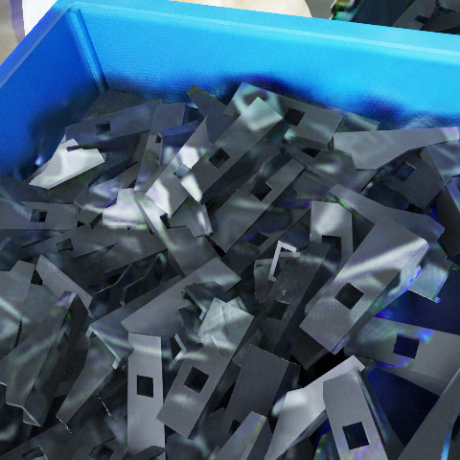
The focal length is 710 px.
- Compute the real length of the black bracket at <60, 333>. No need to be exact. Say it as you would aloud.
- two inches
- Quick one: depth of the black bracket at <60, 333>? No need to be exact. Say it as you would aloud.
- ten inches
